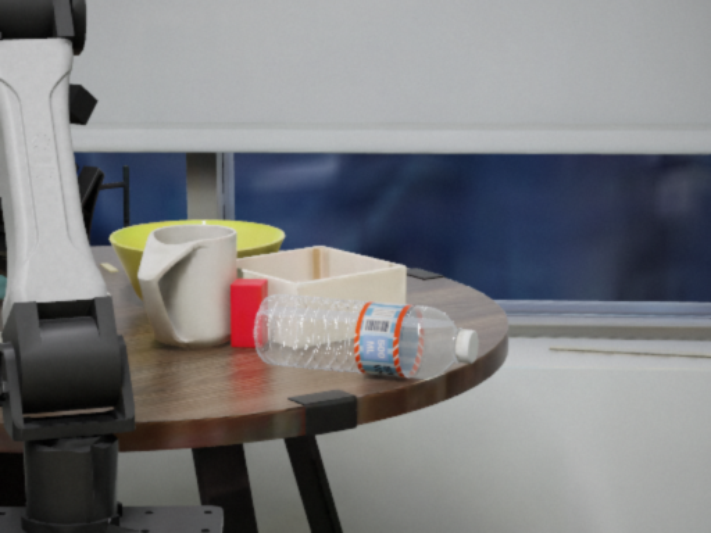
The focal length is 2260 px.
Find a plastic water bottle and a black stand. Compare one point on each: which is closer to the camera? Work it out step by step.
Plastic water bottle: pixel (347, 349), depth ≈ 195.6 cm
Black stand: pixel (110, 186), depth ≈ 242.0 cm
Depths: 195.6 < 242.0
Closer: plastic water bottle
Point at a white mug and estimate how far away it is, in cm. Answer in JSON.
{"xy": [196, 275], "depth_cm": 206.0}
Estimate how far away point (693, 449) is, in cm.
281.0
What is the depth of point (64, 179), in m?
1.536
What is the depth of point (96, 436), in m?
1.494
